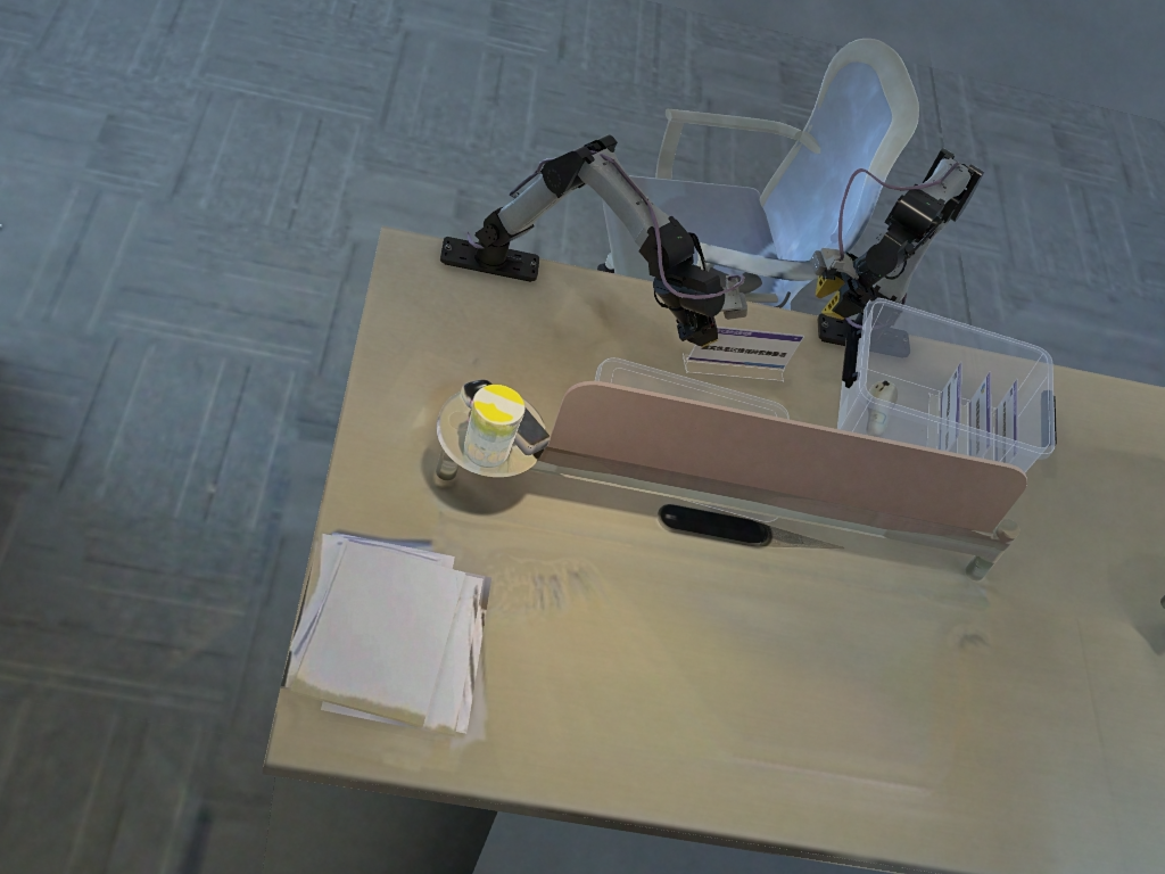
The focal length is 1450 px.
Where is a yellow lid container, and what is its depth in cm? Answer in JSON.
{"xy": [481, 440], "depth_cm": 236.9}
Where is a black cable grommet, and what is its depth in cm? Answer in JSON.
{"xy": [752, 533], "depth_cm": 266.2}
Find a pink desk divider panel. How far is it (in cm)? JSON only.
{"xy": [836, 454], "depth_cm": 247.3}
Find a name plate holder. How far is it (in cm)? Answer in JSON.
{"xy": [712, 360], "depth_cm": 277.2}
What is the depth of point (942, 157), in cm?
274.6
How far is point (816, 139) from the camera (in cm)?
359.5
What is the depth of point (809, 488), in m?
2.551
